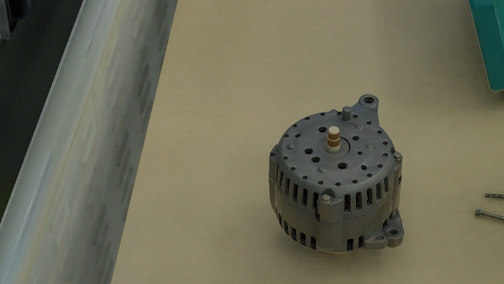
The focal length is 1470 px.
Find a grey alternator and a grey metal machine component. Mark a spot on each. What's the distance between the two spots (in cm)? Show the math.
Grey alternator: pixel (383, 223), depth ~ 163.2 cm
Grey metal machine component: pixel (372, 142), depth ~ 160.3 cm
Offset in the image plane ~ 9.1 cm
Depth offset = 163.2 - 160.3 = 2.9 cm
Total distance = sqrt(offset in the image plane**2 + depth offset**2) = sqrt(9.1**2 + 2.9**2) = 9.6 cm
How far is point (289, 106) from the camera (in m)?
1.861
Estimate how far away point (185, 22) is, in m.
1.990
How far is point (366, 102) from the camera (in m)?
1.669
